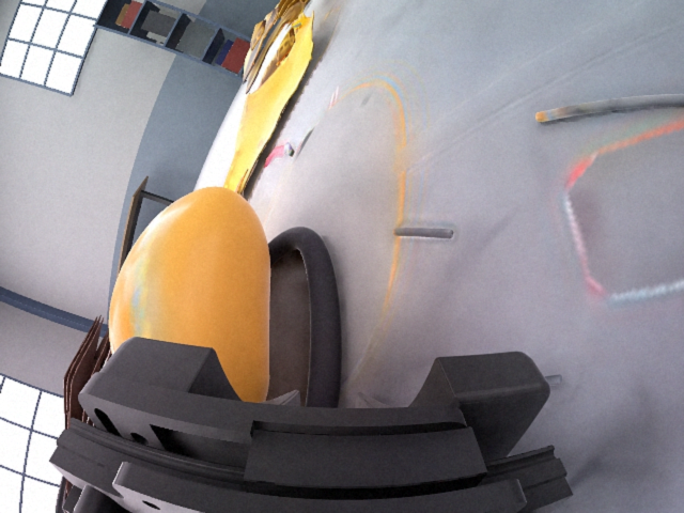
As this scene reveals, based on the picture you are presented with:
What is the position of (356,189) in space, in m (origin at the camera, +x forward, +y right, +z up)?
(0.227, 0.011, 0.051)

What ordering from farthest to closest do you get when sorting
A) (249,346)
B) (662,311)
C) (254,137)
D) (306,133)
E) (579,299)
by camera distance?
(254,137) > (306,133) > (249,346) > (579,299) > (662,311)

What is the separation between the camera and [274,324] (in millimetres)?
281

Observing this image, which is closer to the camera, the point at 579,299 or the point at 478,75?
the point at 579,299

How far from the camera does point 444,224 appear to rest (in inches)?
5.79

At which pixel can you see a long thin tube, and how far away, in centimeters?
[641, 103], 6.6 centimeters

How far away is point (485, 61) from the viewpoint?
0.479 feet

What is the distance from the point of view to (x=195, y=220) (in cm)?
15.0

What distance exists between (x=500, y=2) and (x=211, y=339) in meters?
0.276

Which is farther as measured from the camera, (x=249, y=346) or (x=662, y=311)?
(x=249, y=346)

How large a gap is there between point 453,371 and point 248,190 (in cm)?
56.5

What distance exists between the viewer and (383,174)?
8.01 inches

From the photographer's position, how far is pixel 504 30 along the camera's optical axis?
136mm

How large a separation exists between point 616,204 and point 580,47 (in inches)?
3.47

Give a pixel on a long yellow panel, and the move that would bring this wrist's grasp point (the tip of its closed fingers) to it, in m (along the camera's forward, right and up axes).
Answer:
(247,150), offset (0.468, -0.199, 0.305)

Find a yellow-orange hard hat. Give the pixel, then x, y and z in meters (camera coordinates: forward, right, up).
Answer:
(189, 259), at (0.135, -0.074, -0.001)

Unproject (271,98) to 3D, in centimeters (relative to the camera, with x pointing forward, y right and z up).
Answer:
(60.7, -15.6, 35.2)

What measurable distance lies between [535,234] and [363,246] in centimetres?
11.3

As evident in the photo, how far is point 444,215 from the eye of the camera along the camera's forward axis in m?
0.149

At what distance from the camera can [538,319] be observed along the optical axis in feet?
0.311
